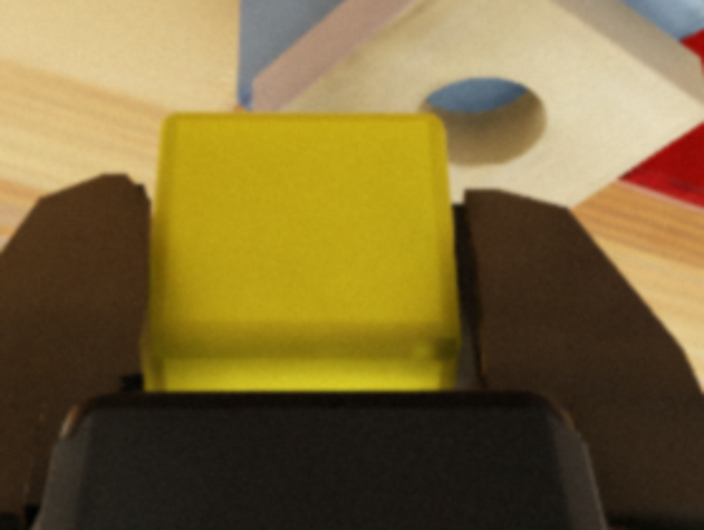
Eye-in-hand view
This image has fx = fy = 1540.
- deeper object, the spot at (172, 521) vs the spot at (586, 364): the spot at (586, 364)
- camera depth of the spot at (99, 281): 13 centimetres
- extra depth of the spot at (223, 281) over the spot at (205, 480): 6 centimetres
- which farther the spot at (498, 518) vs the spot at (82, 188): the spot at (82, 188)
- 3D dist the spot at (586, 364) to the spot at (223, 281): 3 centimetres
- measured distance the spot at (498, 518) to the spot at (99, 281): 6 centimetres
